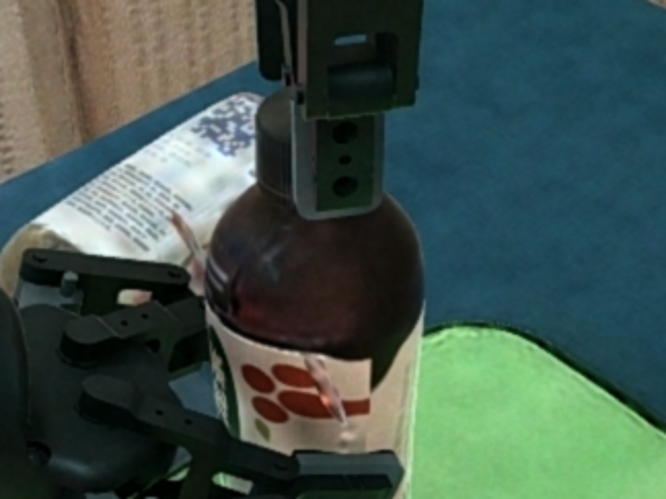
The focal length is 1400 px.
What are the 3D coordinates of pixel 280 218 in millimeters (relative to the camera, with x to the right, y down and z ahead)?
(-15, -9, 399)

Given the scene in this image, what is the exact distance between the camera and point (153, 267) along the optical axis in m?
0.481

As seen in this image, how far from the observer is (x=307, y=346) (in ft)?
1.318

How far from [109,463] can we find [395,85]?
0.149 m

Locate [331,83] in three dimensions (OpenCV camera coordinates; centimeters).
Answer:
(0.0, -3.6, 30.8)

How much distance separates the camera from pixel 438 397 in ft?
1.886

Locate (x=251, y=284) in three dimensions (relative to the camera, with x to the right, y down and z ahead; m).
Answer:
(-0.023, 0.010, 0.400)

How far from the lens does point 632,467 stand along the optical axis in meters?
0.548

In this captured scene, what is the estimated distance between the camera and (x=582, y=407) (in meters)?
0.571

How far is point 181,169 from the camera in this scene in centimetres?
58.6

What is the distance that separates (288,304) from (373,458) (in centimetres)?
6.6

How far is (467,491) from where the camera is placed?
0.537m

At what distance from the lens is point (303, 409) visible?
417 millimetres

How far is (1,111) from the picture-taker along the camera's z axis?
1133mm

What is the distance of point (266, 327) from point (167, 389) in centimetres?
4.8
